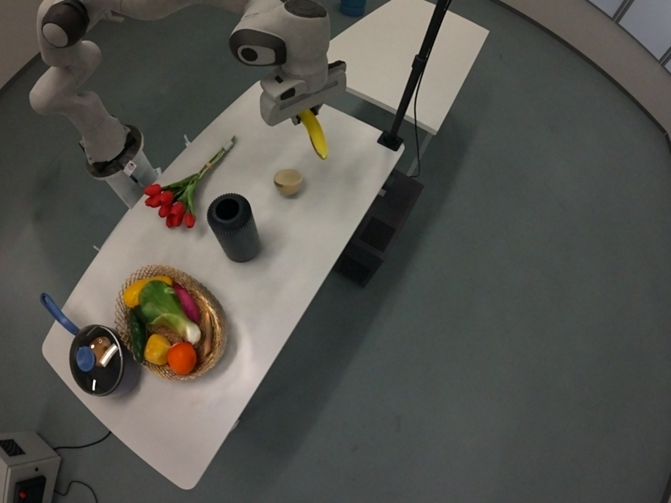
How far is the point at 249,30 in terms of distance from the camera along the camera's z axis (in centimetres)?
42.4

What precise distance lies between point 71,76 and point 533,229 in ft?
8.01

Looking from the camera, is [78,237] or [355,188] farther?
[78,237]

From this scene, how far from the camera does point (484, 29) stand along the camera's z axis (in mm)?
1472

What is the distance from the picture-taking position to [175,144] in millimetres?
1786

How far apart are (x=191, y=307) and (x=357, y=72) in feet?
3.39

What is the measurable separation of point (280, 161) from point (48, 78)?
2.410 ft

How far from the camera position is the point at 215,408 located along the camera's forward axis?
649 millimetres

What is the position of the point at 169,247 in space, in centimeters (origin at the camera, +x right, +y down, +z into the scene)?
(-45.1, -1.1, 77.9)

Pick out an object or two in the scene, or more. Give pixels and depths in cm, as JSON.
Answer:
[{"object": "cookware", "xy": [101, 360], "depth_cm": 55.4}, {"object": "beige dome", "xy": [282, 182], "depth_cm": 82.2}, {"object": "dark ribbed vase", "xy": [236, 233], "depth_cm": 63.3}, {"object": "green bok choy", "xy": [162, 307], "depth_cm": 64.4}, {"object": "yellow banana", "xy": [309, 120], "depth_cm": 66.1}]

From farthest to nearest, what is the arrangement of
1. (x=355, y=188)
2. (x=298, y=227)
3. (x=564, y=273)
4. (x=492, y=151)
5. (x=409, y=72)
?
(x=492, y=151), (x=564, y=273), (x=409, y=72), (x=355, y=188), (x=298, y=227)

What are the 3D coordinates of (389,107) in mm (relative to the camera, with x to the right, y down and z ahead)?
(196, -525, 1063)

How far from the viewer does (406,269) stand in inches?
64.72

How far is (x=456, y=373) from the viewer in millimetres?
1463

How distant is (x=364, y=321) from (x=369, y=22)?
1509mm

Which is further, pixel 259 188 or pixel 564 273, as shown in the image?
pixel 564 273

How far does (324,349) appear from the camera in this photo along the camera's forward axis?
4.757 feet

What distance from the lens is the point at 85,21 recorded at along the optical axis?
33.1 centimetres
